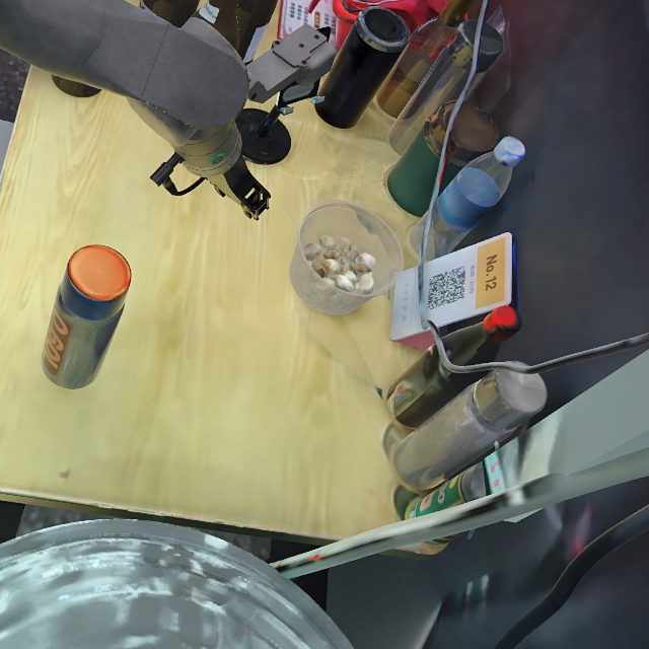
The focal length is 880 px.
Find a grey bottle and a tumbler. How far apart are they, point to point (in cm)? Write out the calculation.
Grey bottle: pixel (80, 350), depth: about 88.6 cm
Tumbler: pixel (358, 91), depth: about 122.6 cm
Difference across the image: about 48.4 cm
Depth difference = 122.6 - 88.6 = 34.0 cm
Straight-line distance = sqrt(difference across the image^2 + depth difference^2) = sqrt(48.4^2 + 34.0^2) = 59.1 cm
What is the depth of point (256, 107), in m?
1.27
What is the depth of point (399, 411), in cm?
105.6
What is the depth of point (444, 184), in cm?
118.5
